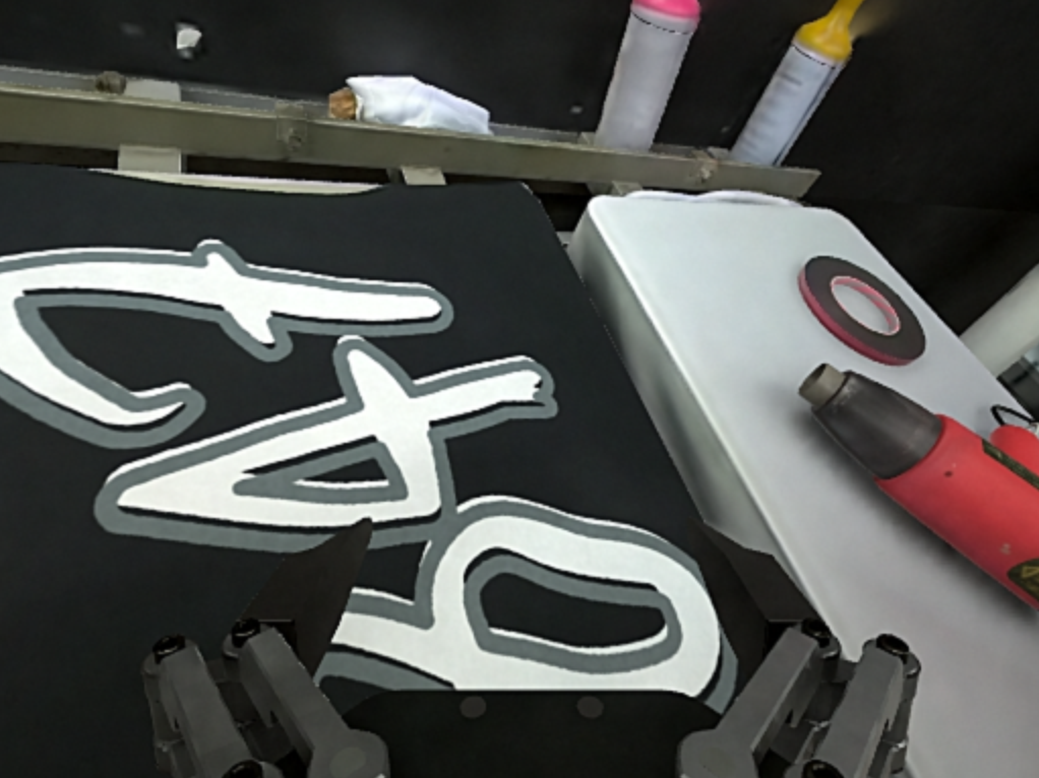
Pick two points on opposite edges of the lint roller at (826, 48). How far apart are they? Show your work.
Physical size ≈ 6.7 cm
Opposite edges: (797, 32), (848, 60)
Size in pixels = √((848 - 797)² + (60 - 32)²) = 58 px
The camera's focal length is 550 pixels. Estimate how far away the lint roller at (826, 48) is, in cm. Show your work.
Depth = focal length · physical size / size in pixels = 550 · 6.7 / 58 = 63.5 cm
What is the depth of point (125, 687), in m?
0.22
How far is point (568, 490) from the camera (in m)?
0.34
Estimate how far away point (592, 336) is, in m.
0.43
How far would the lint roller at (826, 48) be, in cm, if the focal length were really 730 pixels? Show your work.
Depth = focal length · physical size / size in pixels = 730 · 6.7 / 58 = 84.3 cm
